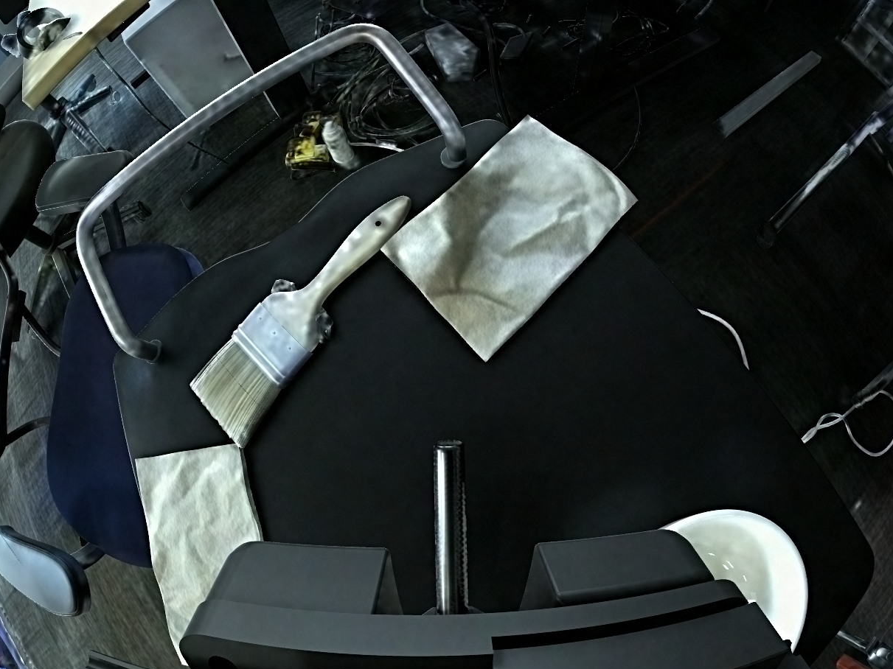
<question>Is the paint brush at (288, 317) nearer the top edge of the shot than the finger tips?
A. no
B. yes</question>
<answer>B. yes</answer>
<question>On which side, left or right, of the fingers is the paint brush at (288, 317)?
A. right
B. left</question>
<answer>B. left</answer>
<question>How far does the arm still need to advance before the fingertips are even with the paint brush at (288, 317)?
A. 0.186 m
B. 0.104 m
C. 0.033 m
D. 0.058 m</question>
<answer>A. 0.186 m</answer>
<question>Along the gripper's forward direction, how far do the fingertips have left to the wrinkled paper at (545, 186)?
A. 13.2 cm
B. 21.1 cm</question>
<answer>B. 21.1 cm</answer>
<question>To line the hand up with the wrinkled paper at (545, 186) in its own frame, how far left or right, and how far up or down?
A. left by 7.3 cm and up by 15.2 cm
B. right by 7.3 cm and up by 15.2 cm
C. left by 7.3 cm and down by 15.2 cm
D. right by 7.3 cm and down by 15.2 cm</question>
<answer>B. right by 7.3 cm and up by 15.2 cm</answer>
